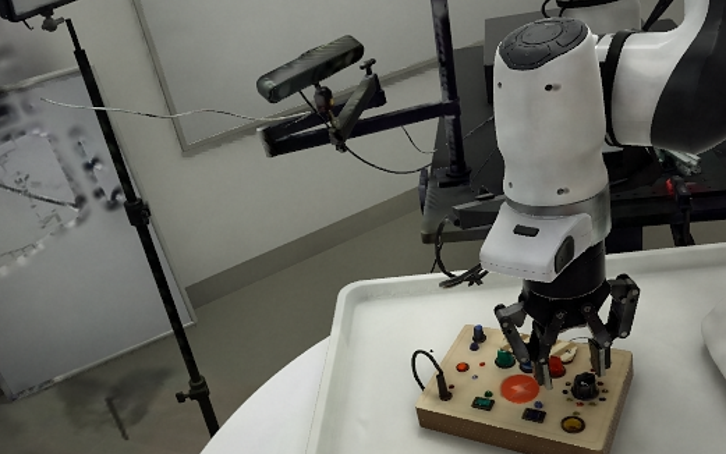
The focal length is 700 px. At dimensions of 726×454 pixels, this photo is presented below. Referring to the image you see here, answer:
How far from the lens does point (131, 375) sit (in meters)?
2.19

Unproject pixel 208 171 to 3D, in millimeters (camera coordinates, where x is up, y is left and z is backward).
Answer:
(183, 514, -2328)

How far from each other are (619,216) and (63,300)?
5.686 feet

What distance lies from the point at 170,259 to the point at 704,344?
5.830 ft

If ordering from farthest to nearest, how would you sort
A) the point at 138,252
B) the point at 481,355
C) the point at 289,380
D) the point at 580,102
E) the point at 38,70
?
the point at 138,252, the point at 38,70, the point at 289,380, the point at 481,355, the point at 580,102

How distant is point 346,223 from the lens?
2.67 m

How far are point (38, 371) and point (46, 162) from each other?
670 millimetres

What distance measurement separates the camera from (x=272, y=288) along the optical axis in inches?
98.08

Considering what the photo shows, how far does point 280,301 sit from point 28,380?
82.7 cm

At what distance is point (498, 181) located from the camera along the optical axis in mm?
1216

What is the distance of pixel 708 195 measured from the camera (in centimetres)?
104.2

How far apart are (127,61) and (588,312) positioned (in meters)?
1.79

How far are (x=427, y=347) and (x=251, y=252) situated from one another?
1702mm

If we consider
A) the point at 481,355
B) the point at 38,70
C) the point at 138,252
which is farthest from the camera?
the point at 138,252

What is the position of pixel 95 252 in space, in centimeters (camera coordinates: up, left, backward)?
(-8.0, 82.5, -215.5)

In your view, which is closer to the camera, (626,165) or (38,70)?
(626,165)

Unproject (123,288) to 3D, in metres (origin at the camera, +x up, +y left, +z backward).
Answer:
(-0.198, 0.764, -2.227)

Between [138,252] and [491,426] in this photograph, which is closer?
[491,426]

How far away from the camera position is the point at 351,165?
2.60 m

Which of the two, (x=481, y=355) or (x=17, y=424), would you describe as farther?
(x=17, y=424)

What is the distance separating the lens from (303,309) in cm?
233.8

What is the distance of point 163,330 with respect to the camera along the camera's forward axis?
2.33 metres

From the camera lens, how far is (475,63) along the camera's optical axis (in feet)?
6.10
